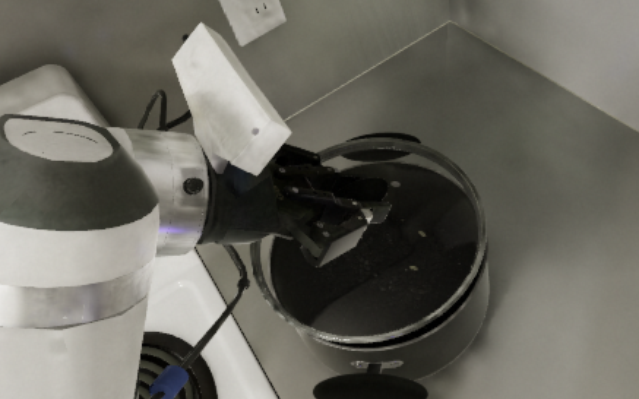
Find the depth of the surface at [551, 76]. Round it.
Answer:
76 centimetres.
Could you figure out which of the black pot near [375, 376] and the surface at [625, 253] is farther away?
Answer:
The surface at [625, 253] sits farther back.
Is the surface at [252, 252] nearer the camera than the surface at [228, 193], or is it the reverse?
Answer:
The surface at [228, 193], I think.
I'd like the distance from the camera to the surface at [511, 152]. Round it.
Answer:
About 71 centimetres from the camera.
